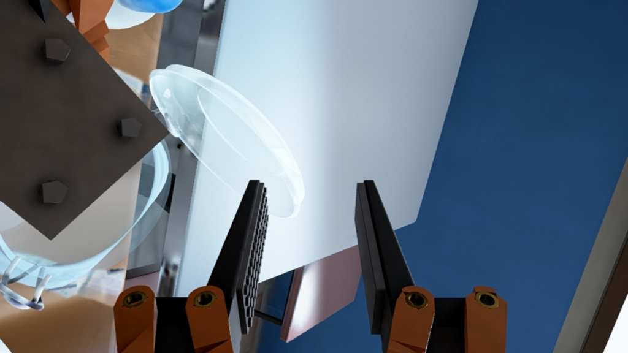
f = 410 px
<question>what is distance of point 472,39 to the camera
Tell me briefly.</question>
<answer>Roughly 45.2 in.</answer>
<question>If I'm looking through this camera, how far away is point 271,296? Tell me briefly.</question>
<answer>It's 66.6 in away.</answer>
<question>Camera distance of point 579,116? Tell me briefly.</question>
<answer>40.4 in or so.</answer>
<question>So which is further, point 321,271 or point 82,118? Tell me briefly.</question>
<answer>It's point 321,271.</answer>
<question>Which object has the greater depth, point 524,62 or point 224,328? Tell me briefly.</question>
<answer>The farther one is point 524,62.</answer>
